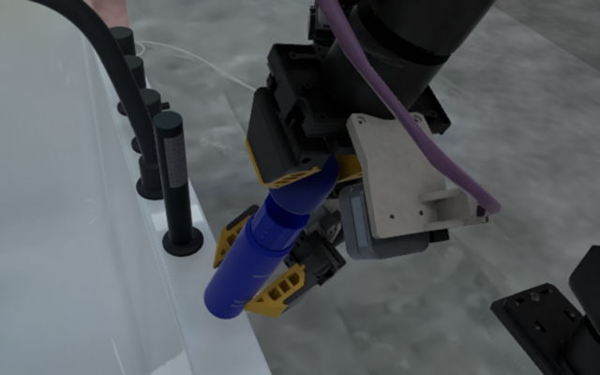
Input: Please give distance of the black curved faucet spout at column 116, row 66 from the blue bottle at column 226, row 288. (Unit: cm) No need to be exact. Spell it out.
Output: Twenty-seven centimetres
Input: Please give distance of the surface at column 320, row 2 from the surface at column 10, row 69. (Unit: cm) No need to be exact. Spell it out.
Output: One hundred twenty-two centimetres
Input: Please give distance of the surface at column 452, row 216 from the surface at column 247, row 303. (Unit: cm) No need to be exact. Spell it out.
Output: Twenty-nine centimetres
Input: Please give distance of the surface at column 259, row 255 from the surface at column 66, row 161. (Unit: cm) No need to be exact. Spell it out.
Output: One hundred two centimetres
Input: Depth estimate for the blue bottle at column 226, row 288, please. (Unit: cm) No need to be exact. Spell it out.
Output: Fifty centimetres
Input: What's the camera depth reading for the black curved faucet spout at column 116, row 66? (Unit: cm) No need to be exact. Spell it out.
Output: Fifty-eight centimetres
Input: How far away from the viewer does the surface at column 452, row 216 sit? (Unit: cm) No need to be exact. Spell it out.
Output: Twenty-nine centimetres
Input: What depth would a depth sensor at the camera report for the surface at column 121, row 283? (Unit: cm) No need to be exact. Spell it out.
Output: One hundred sixteen centimetres
